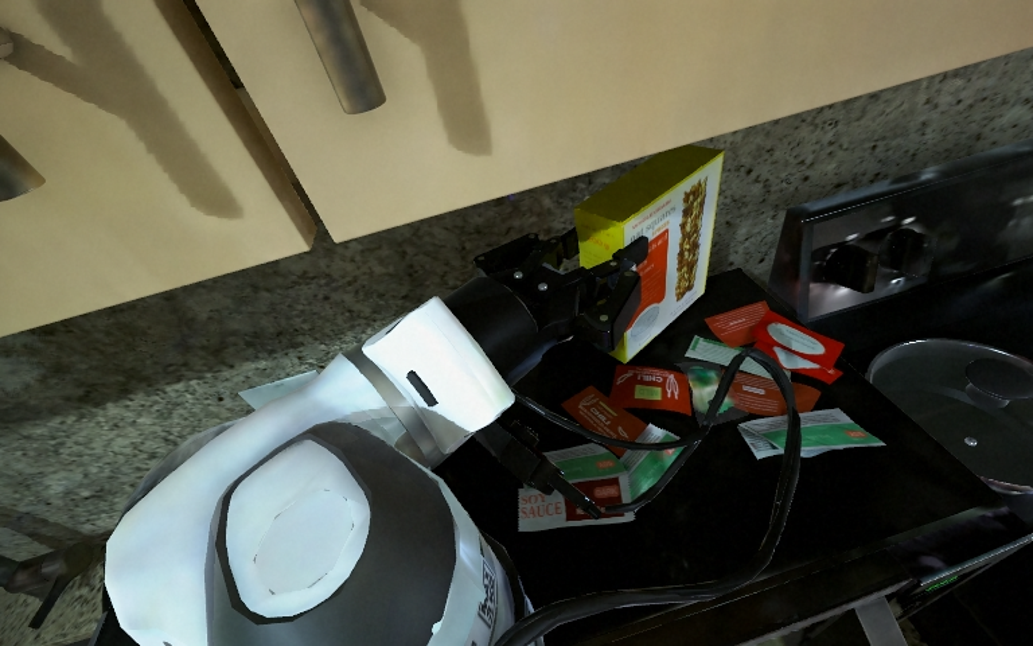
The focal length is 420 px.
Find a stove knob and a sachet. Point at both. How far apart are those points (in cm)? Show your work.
Stove knob: pixel (848, 264), depth ≈ 50.6 cm
Sachet: pixel (821, 345), depth ≈ 42.4 cm
Difference in the image plane ≈ 12.9 cm
Depth difference = 50.6 - 42.4 = 8.2 cm
Straight-line distance = sqrt(difference in the image plane^2 + depth difference^2) = sqrt(12.9^2 + 8.2^2) = 15.3 cm
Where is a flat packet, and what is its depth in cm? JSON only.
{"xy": [834, 435], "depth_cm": 35.1}
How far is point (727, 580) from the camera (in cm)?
17.2
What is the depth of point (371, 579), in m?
0.13
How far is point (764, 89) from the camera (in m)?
0.16
